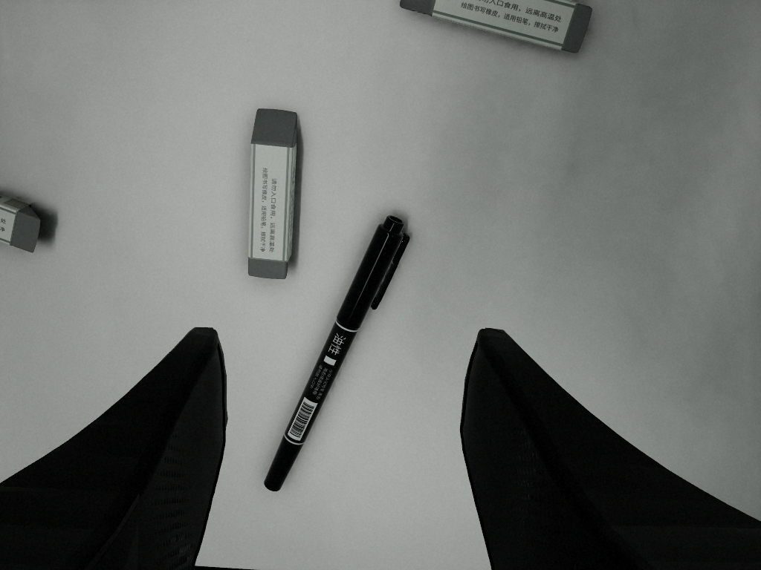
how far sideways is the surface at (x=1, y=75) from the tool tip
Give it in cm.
left: 13.3 centimeters
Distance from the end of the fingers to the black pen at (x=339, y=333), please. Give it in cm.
15.9 centimeters
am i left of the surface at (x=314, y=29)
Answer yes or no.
no
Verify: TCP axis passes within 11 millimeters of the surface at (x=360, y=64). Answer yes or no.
no
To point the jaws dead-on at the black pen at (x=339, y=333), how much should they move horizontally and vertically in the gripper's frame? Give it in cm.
left: 0.6 centimeters, down: 7.8 centimeters
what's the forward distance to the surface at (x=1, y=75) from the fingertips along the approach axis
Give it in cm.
16.9 centimeters
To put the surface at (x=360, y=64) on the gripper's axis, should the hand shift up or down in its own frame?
up
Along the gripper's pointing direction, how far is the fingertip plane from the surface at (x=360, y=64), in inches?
6.3 inches
